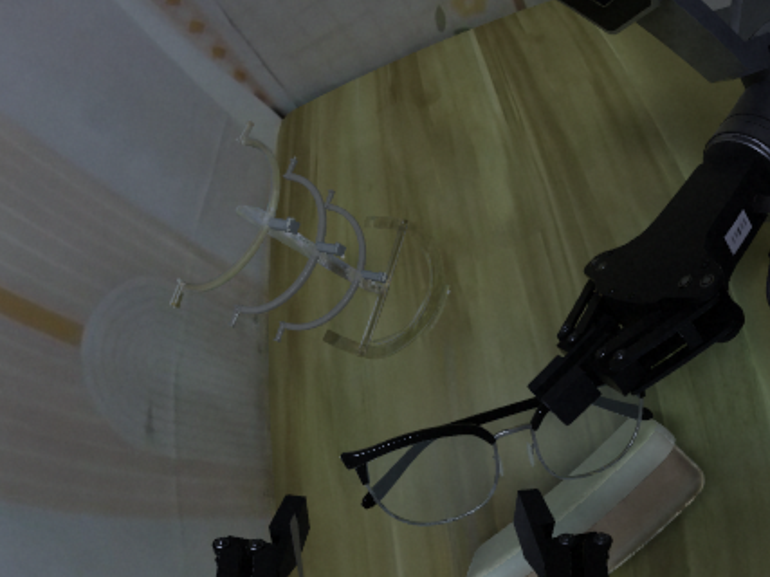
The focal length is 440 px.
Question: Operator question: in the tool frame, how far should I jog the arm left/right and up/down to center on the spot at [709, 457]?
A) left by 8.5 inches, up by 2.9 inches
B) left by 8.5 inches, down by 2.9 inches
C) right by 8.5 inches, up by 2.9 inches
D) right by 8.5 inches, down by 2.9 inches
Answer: D) right by 8.5 inches, down by 2.9 inches

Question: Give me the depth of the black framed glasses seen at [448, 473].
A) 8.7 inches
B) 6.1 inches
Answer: B) 6.1 inches

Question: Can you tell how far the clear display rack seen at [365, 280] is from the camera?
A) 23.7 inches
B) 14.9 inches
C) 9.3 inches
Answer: B) 14.9 inches

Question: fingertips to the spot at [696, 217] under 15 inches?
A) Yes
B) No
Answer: A) Yes

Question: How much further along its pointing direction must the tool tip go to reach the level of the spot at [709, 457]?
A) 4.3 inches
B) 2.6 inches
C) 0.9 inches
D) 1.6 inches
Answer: A) 4.3 inches

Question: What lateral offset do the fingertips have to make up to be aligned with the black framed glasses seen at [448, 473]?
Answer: Right by 0.6 inches

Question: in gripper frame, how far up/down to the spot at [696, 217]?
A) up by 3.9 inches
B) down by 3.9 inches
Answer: A) up by 3.9 inches

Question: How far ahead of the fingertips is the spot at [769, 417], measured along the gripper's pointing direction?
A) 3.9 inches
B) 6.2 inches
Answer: A) 3.9 inches

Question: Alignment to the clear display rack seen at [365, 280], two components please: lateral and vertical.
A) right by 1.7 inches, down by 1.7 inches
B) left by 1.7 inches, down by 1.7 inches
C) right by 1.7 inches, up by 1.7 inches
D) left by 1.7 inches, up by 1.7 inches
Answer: D) left by 1.7 inches, up by 1.7 inches

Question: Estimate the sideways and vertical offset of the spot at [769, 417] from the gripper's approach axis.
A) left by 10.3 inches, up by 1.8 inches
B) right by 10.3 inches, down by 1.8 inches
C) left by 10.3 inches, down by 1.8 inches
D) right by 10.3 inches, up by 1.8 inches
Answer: B) right by 10.3 inches, down by 1.8 inches

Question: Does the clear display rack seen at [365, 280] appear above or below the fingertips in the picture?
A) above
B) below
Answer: A) above

